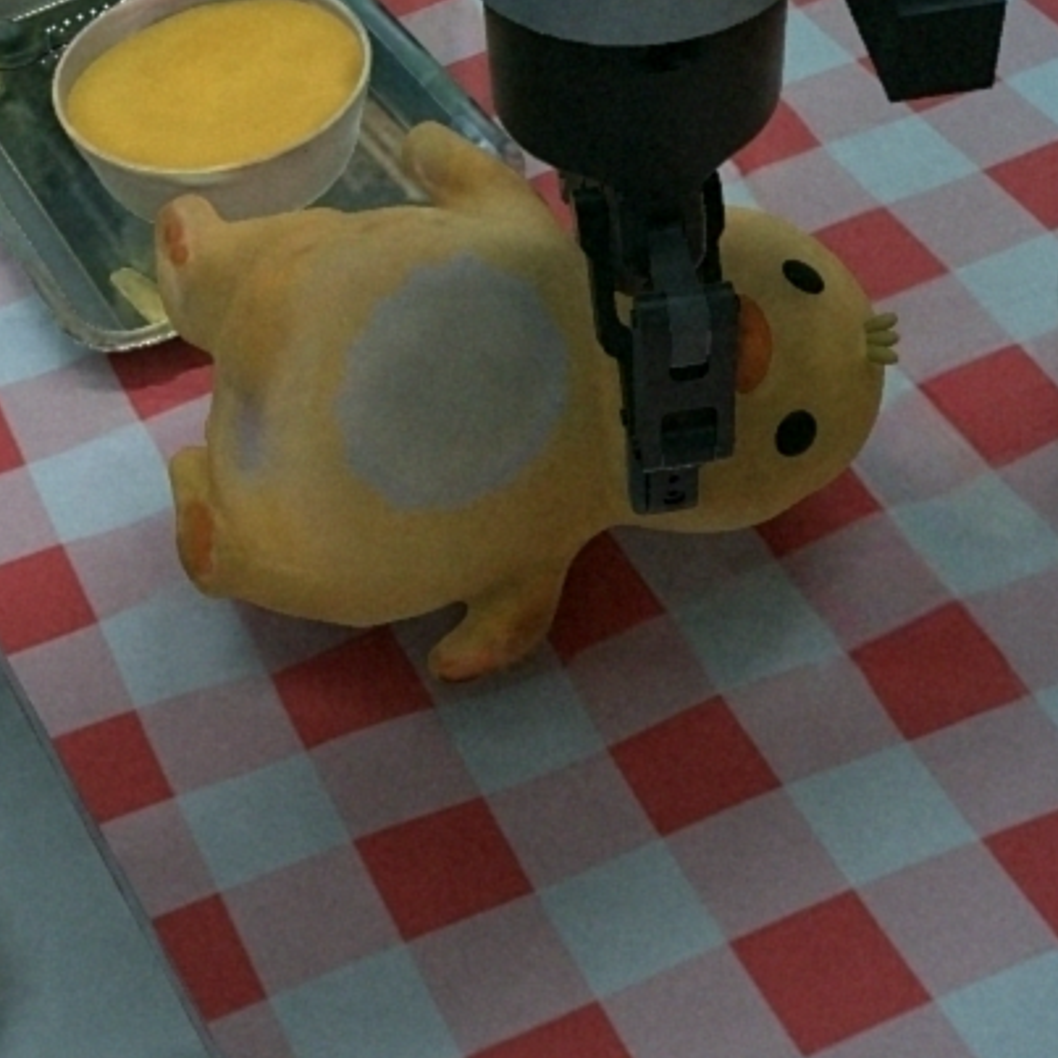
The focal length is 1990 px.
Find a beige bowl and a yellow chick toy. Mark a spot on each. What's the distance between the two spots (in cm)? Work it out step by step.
Beige bowl: at (297, 187), depth ≈ 71.5 cm
Yellow chick toy: at (337, 500), depth ≈ 54.2 cm
Offset across the image ≈ 11.6 cm
Depth offset = 71.5 − 54.2 = 17.3 cm
Straight-line distance = √(offset across the image² + depth offset²) = √(11.6² + 17.3²) = 20.8 cm
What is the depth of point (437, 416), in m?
0.537
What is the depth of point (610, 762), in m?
0.591
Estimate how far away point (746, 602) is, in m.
0.625
